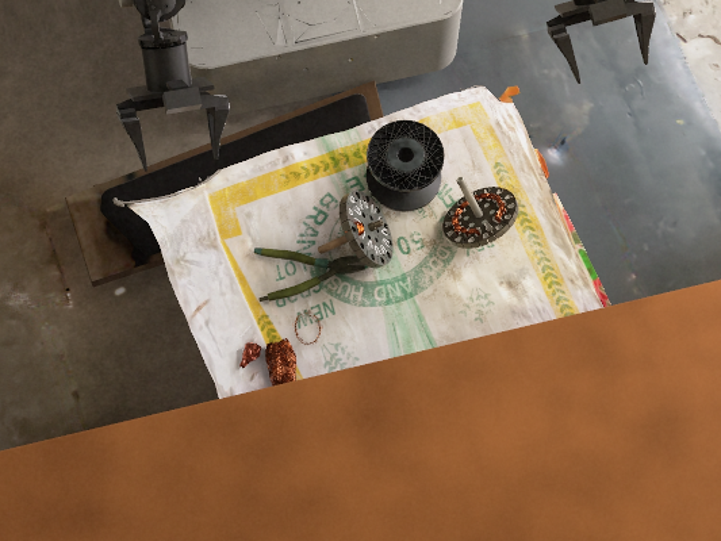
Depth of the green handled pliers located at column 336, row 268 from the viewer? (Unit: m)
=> 2.50 metres.
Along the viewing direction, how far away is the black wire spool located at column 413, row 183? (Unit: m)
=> 2.49 metres.
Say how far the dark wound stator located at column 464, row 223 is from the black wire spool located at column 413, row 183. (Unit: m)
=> 0.10 metres.
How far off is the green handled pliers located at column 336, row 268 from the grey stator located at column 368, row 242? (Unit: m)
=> 0.09 metres.
